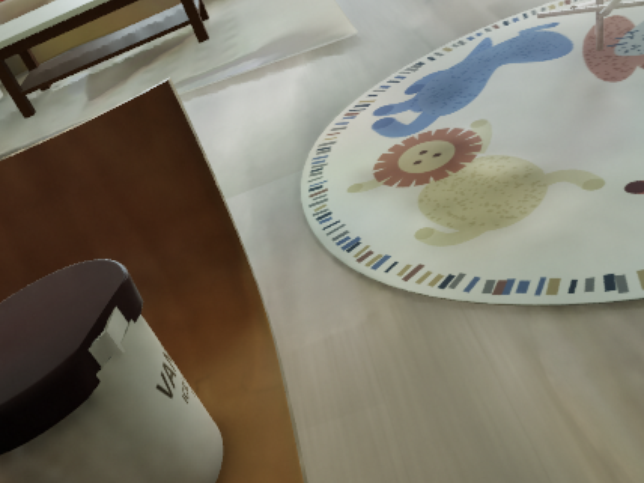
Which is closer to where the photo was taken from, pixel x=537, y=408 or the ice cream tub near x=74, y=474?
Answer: the ice cream tub near x=74, y=474
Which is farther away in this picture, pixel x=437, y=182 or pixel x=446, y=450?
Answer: pixel x=437, y=182
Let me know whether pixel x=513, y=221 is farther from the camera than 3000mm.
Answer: no
